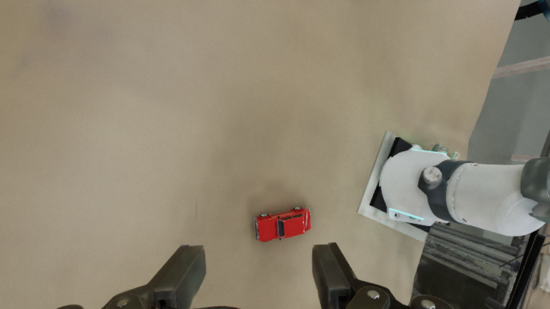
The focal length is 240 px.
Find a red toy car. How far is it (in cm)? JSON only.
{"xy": [269, 225], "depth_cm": 43.8}
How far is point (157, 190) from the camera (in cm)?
39.2
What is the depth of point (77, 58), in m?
0.343
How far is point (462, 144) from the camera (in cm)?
66.5
